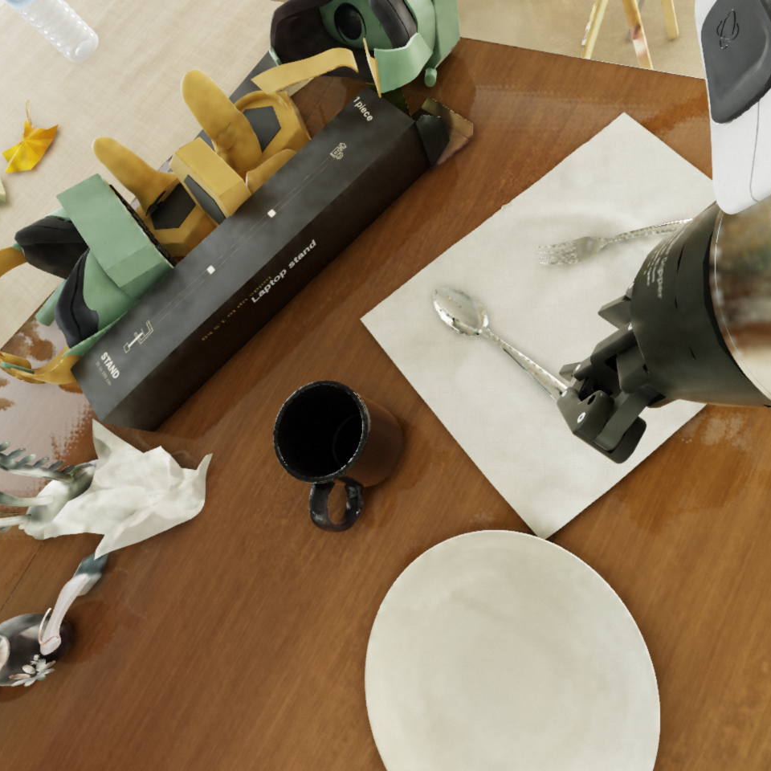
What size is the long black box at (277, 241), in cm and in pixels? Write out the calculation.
True span: about 50.6 cm
Edges: (93, 410), (433, 98)
Apparent span = sqrt((433 - 93)^2 + (410 - 98)^2) = 461 px
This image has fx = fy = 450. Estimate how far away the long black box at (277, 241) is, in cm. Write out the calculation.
Depth = focal length * true span / apparent span = 450 * 50.6 / 461 = 49.4 cm
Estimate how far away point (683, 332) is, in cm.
14.6
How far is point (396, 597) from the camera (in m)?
0.375
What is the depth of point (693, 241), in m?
0.142
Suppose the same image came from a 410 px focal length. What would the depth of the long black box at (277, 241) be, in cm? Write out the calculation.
Depth = focal length * true span / apparent span = 410 * 50.6 / 461 = 45.0 cm
